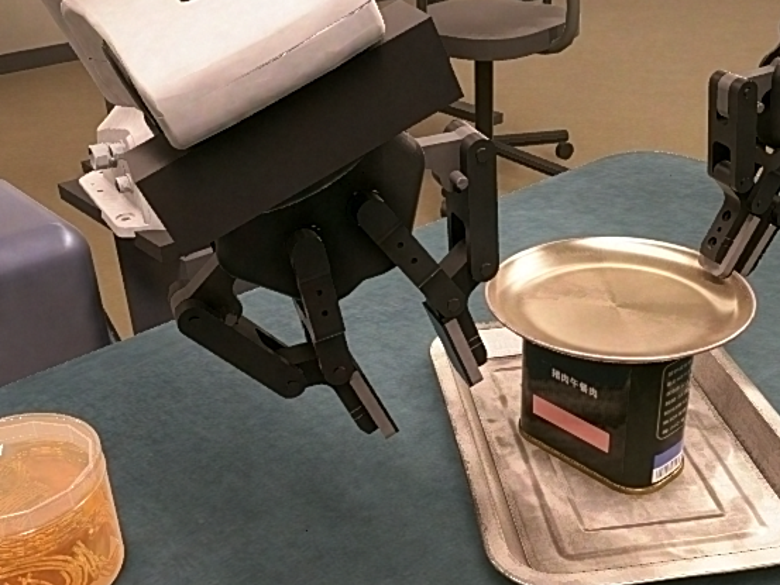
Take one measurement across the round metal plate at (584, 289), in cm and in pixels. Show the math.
Physical span ~ 14.1 cm
Edges: (485, 300), (755, 300)
Apparent span = 755 - 485 = 270 px
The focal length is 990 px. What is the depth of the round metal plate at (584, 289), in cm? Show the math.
Depth = focal length * physical span / apparent span = 990 * 14.1 / 270 = 51.7 cm
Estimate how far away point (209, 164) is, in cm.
26.0
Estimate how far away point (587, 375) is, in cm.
52.2
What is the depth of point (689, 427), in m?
0.589
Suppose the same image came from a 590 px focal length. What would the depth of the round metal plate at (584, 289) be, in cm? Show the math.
Depth = focal length * physical span / apparent span = 590 * 14.1 / 270 = 30.8 cm
